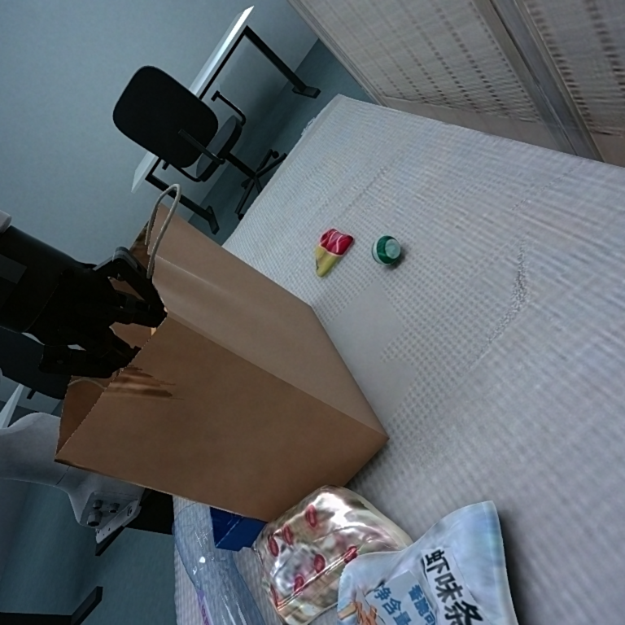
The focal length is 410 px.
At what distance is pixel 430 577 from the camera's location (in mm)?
289

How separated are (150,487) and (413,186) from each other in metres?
0.49

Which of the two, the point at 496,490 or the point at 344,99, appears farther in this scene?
the point at 344,99

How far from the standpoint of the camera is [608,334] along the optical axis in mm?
319

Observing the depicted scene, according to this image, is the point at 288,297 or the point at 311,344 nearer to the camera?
the point at 311,344

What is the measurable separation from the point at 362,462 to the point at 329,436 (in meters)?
0.06

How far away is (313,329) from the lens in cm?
54.7

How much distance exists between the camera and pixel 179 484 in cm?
37.1

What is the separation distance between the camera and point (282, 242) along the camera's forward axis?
2.705ft

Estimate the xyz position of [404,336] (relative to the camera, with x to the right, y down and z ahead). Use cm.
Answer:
(10.5, 2.7, 47.2)

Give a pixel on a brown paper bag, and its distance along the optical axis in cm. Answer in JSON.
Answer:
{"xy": [233, 434], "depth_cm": 35.9}

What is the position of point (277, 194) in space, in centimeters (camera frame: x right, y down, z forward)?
(-8.3, -27.7, 96.7)

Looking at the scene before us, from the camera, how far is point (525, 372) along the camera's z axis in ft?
1.16

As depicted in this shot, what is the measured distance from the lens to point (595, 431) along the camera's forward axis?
0.30 metres

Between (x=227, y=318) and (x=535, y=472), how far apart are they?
10.98 inches

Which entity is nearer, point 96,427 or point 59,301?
point 96,427

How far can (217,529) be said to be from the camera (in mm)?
482

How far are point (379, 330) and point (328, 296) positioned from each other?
137 mm
